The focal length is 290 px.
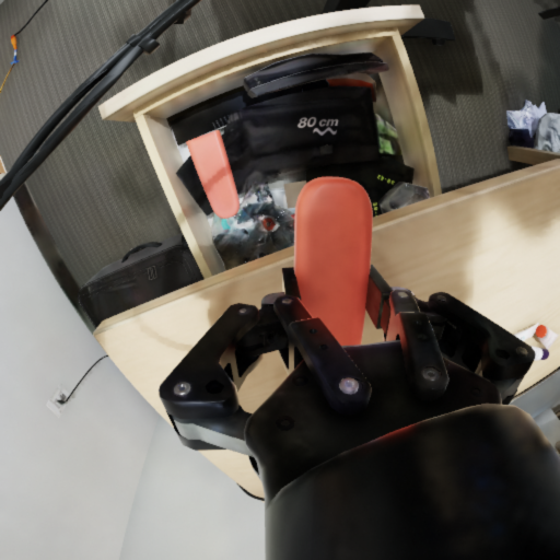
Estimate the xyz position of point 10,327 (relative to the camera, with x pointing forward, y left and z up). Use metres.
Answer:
(0.652, 0.900, -0.159)

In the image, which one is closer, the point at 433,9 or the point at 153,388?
the point at 153,388

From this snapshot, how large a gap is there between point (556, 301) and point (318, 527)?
41.7 centimetres

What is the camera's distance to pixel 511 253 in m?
0.221

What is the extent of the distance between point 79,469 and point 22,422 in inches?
10.72

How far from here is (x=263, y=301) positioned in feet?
0.440

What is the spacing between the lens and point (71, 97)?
0.063 metres

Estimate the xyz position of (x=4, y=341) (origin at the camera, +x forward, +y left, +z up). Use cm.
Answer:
(61.3, 89.0, -20.0)

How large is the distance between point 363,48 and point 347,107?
0.321 feet

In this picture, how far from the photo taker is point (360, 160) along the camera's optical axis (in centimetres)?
34.6

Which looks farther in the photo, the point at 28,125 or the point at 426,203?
the point at 28,125

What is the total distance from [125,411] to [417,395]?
134.3 centimetres

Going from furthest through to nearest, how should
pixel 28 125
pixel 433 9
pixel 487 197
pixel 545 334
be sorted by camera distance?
pixel 28 125, pixel 433 9, pixel 545 334, pixel 487 197

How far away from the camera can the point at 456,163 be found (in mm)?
881

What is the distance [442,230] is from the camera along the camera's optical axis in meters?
0.211

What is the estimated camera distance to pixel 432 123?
0.818m

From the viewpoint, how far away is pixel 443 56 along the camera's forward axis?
2.286 feet
